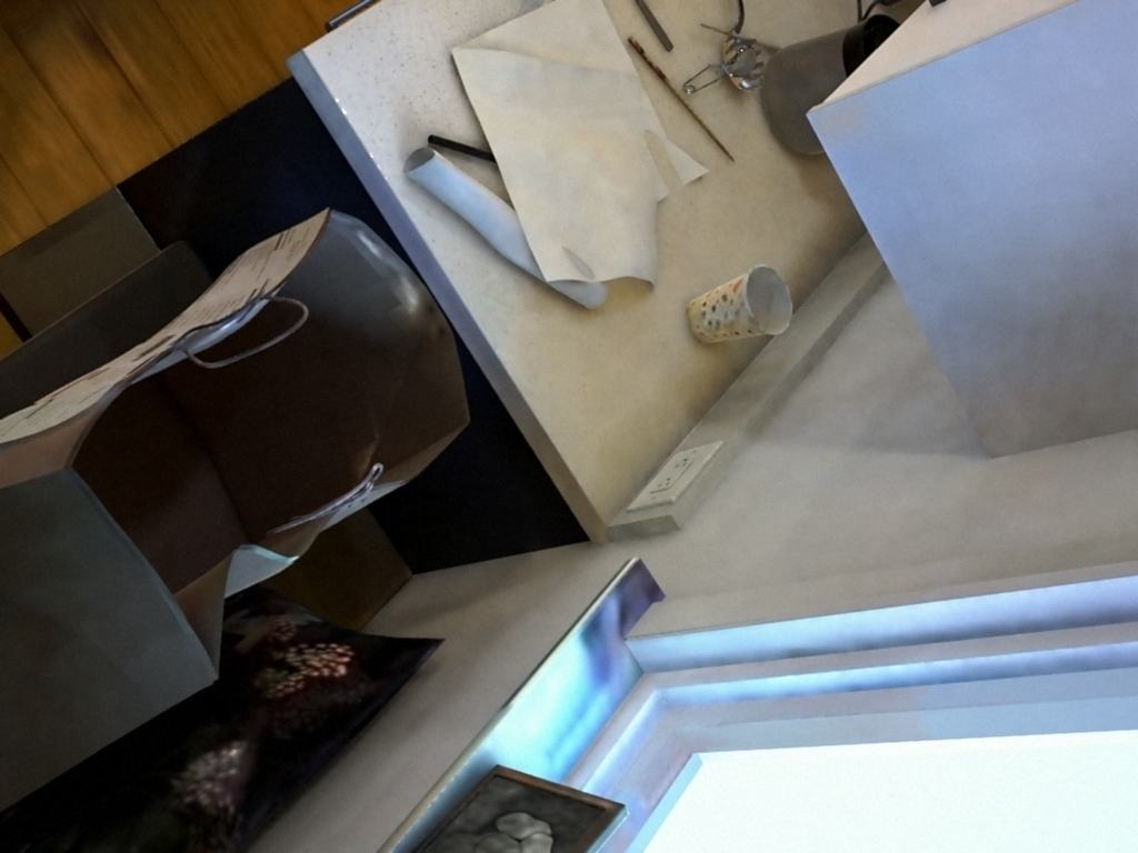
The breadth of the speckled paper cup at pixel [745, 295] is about 0.07 m.
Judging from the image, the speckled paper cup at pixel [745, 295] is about 0.13 m long.
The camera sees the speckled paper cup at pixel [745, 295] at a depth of 1.93 m.
